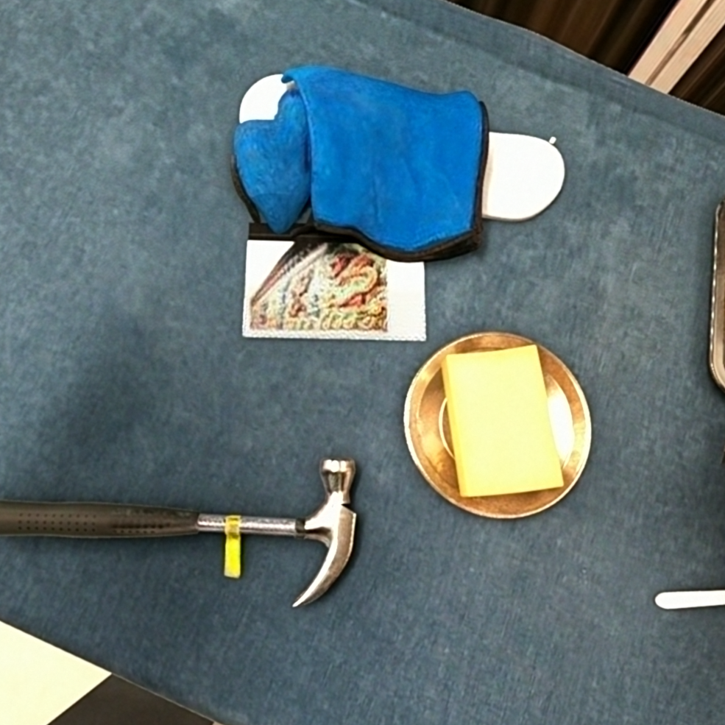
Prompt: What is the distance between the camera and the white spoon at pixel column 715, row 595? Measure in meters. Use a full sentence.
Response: The image puts the white spoon at pixel column 715, row 595 at a depth of 0.394 metres.

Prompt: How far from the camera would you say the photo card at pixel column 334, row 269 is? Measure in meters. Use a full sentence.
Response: Relative to the camera, the photo card at pixel column 334, row 269 sits at a depth of 0.445 metres.

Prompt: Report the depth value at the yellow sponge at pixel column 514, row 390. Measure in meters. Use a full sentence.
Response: Judging by eye, the yellow sponge at pixel column 514, row 390 is 0.398 metres from the camera.

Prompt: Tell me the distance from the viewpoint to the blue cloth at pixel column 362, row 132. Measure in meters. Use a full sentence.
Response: The distance between the lens and the blue cloth at pixel column 362, row 132 is 0.424 metres.

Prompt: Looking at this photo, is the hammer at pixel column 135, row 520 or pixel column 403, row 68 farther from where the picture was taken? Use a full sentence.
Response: Between the hammer at pixel column 135, row 520 and pixel column 403, row 68, the object deeper in the scene is pixel column 403, row 68.

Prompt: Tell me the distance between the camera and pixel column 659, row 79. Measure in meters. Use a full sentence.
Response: Measured from the camera, pixel column 659, row 79 is 0.617 metres away.

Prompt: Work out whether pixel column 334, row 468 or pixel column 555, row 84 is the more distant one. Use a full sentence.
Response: Looking at pixel column 334, row 468 and pixel column 555, row 84, the one further back is pixel column 555, row 84.

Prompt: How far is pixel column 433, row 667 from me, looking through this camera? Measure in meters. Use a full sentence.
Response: Measured from the camera, pixel column 433, row 667 is 0.381 metres away.

